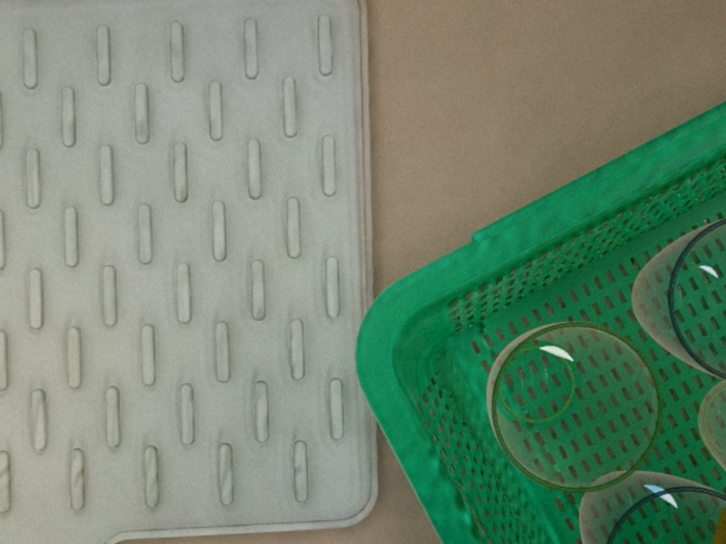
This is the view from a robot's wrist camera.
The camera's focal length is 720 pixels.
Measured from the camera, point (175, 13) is 401 mm away.
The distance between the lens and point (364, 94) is 394 mm.
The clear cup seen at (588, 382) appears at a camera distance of 372 mm.
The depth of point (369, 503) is 386 mm.
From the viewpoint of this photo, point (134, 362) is 395 mm away.
